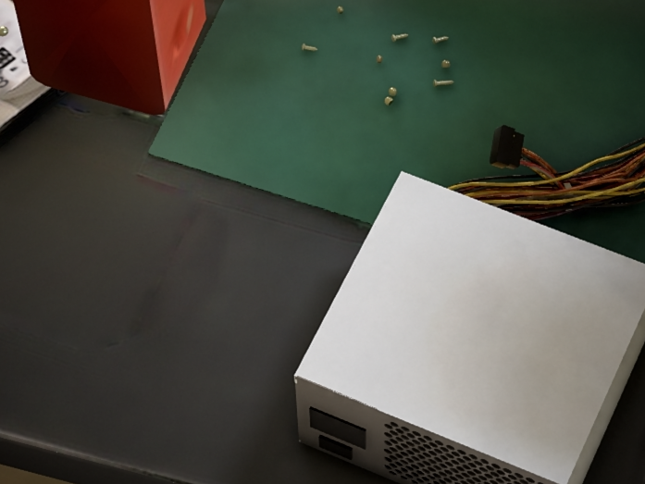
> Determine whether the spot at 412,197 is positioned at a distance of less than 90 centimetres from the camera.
nope
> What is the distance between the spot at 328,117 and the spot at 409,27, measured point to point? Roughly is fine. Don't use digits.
eight centimetres
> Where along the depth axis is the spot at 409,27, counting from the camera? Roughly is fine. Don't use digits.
one hundred thirty-two centimetres
